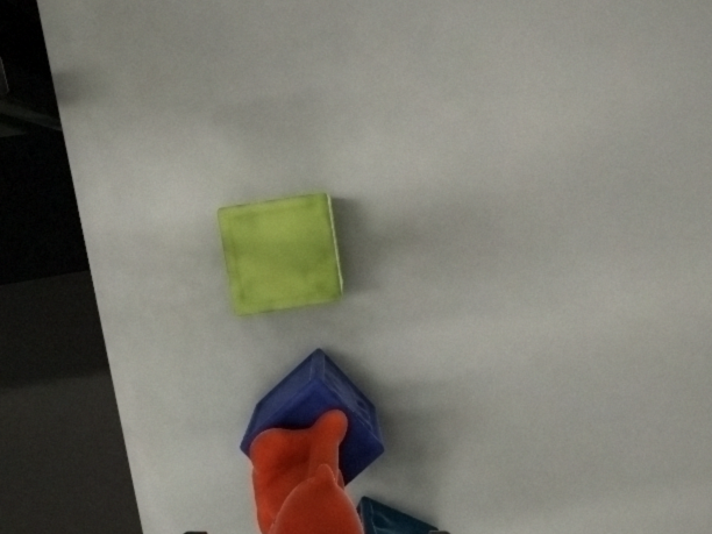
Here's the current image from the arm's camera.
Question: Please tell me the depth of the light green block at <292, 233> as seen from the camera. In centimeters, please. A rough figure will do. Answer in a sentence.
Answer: It's about 23 centimeters away.

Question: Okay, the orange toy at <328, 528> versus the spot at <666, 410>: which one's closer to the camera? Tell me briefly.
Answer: Closer: the orange toy at <328, 528>

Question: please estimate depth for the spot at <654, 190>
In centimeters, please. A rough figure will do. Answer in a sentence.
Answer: The depth is 29 centimeters.

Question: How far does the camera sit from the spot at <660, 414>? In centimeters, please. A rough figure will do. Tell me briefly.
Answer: Looks like 31 centimeters.

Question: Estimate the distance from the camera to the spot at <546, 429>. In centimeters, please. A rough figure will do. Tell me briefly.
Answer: Maybe 31 centimeters.

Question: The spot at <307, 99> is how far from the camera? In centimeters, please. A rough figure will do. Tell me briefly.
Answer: Maybe 28 centimeters.

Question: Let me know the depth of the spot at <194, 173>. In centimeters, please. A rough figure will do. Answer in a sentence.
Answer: The camera is 28 centimeters from the spot at <194, 173>.

